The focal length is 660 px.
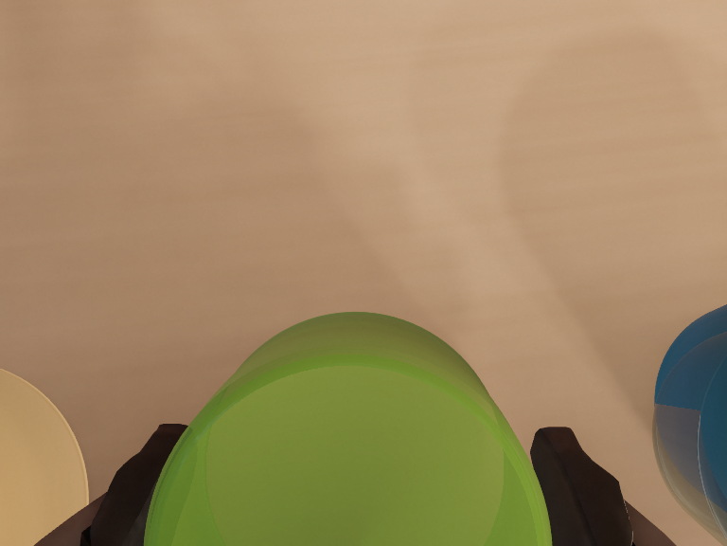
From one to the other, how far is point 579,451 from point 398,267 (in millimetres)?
91

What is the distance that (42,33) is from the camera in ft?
0.64

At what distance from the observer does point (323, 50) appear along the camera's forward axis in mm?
194

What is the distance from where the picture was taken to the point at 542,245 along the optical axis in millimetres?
186

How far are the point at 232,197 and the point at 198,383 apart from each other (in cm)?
5.3

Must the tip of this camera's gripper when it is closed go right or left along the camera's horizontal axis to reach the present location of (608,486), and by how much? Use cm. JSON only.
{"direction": "right", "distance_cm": 3.8}

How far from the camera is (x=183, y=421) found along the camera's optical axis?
0.18 meters

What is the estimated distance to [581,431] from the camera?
0.588 ft

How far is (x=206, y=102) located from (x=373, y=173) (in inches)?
2.08

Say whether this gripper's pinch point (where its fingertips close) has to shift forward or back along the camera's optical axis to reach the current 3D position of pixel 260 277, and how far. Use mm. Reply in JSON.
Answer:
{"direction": "forward", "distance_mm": 71}

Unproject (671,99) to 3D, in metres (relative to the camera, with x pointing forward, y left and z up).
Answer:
(0.191, -0.089, 0.050)

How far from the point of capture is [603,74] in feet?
0.63

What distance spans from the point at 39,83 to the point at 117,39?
2.6cm

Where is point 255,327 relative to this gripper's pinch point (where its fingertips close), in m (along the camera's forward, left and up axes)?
(0.069, 0.028, 0.016)

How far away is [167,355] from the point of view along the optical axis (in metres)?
0.18

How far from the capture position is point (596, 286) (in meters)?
0.18

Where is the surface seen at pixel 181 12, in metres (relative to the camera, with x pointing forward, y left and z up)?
(0.195, 0.054, 0.077)

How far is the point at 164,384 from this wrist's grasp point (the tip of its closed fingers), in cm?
8.6

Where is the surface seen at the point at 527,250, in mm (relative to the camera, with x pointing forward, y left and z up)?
(186, -46, 6)

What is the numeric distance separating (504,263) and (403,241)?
2.9 centimetres

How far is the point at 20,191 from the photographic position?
189 mm

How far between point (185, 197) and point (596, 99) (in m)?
0.12
